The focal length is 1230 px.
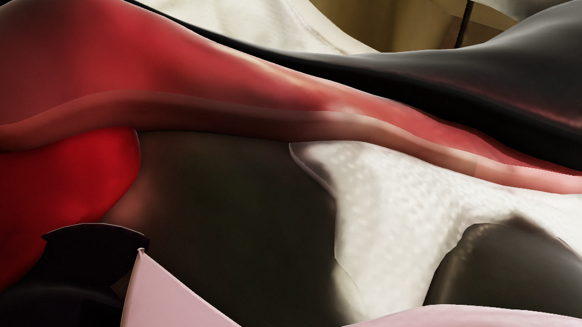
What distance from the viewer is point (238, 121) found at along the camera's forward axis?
388mm

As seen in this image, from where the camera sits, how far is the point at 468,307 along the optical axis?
34.6cm

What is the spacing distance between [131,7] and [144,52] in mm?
26

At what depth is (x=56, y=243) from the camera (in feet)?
1.153

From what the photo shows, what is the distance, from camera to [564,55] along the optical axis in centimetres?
45.6

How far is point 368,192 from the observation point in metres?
0.396

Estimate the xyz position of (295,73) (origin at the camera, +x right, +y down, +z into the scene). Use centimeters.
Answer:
(0.1, -3.0, 41.3)

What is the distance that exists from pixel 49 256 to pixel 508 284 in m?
0.145

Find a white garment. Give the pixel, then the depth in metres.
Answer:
(380, 229), 0.390 metres

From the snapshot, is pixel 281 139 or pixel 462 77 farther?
pixel 462 77

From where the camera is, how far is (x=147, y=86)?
14.80 inches

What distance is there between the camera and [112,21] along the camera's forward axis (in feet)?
1.257

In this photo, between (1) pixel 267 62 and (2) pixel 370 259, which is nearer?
(2) pixel 370 259

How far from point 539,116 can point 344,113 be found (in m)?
0.078

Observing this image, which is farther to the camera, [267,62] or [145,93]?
[267,62]

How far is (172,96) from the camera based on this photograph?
379 millimetres

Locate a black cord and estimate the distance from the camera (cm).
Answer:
(469, 4), 103.3 cm

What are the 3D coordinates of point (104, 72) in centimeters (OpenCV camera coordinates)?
(-5.7, -2.8, 37.2)

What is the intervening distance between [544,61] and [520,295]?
105mm
